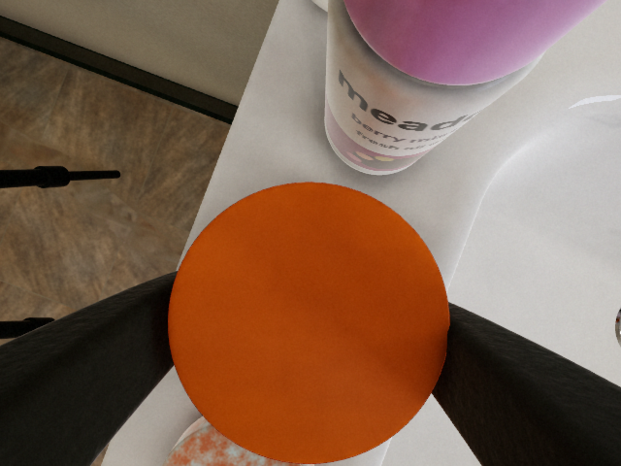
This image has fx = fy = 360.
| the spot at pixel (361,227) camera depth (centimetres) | 7.4 |
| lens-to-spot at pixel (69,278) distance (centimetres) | 100.4 |
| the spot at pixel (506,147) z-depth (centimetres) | 13.2 |
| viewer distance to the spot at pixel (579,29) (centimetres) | 12.9 |
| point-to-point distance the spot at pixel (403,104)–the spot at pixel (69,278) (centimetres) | 116.6 |
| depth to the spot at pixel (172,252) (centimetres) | 99.6 |
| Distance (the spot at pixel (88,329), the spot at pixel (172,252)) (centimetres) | 99.1 |
